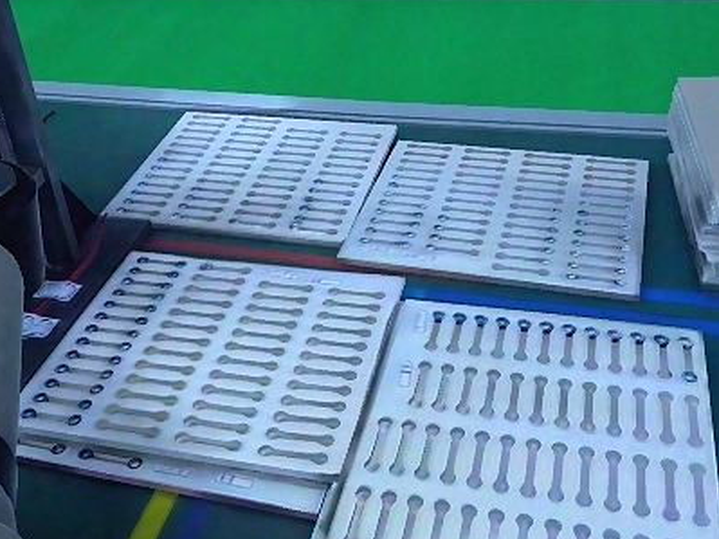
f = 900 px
the white tray at pixel (x=292, y=379) camera depth = 63.9 cm.
distance camera to the spot at (x=563, y=235) = 77.8 cm.
range to the spot at (x=545, y=507) = 53.4 cm.
